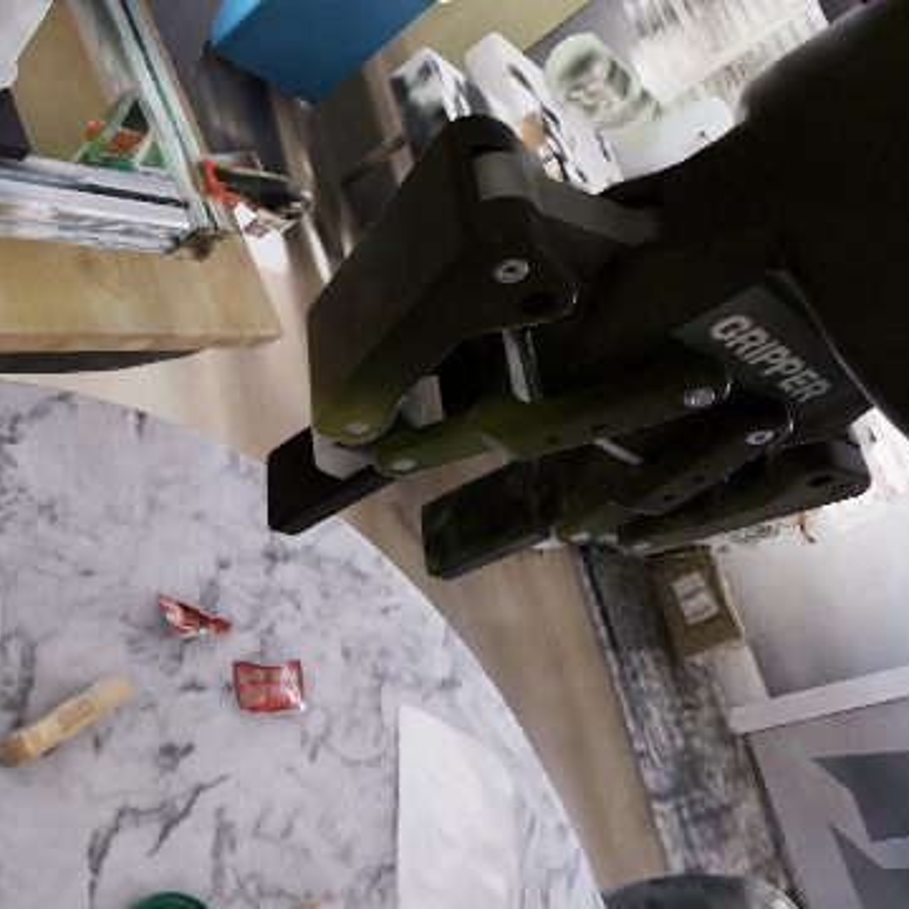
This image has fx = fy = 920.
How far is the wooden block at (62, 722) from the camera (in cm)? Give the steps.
Real size ≈ 7.8 cm
Endpoints: (2, 759), (128, 682)
Size in pixels = √((128 − 2)² + (759 − 682)²) = 148 px
Distance from the camera = focal length × real size ÷ size in pixels = 920 × 7.8 ÷ 148 = 48.5 cm
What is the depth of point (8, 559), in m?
0.540
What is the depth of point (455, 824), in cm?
73.8
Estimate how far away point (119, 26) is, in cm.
68.3
